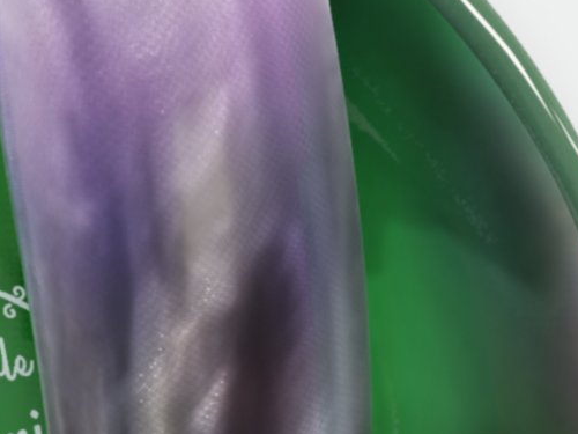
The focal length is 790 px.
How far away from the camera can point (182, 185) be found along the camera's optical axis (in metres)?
0.07

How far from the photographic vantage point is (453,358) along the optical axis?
133mm

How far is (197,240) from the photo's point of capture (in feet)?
0.23

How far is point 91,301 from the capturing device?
73mm

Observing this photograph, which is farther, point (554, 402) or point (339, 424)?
point (554, 402)

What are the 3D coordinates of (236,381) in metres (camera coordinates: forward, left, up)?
(0.075, 0.005, -0.016)

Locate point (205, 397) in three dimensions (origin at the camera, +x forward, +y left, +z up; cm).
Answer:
(7.5, 0.8, -1.7)

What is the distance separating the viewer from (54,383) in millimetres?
79

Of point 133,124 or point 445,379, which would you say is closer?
point 133,124

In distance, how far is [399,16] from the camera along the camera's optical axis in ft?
0.33

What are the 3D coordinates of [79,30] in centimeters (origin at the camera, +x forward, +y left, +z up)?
(6.7, 1.8, 1.6)

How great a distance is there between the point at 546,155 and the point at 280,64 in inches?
1.71

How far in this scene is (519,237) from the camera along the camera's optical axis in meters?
0.11

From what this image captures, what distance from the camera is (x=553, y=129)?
98 millimetres

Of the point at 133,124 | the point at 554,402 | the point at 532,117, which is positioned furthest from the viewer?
the point at 554,402

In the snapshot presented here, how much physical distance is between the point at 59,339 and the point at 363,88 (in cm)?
6.1

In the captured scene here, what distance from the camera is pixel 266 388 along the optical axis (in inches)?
3.03

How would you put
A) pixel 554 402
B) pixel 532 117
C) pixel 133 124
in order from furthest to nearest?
pixel 554 402
pixel 532 117
pixel 133 124

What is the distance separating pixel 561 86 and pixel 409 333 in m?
0.05

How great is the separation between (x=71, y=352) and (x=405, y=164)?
0.06 m

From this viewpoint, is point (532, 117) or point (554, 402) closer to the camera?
point (532, 117)
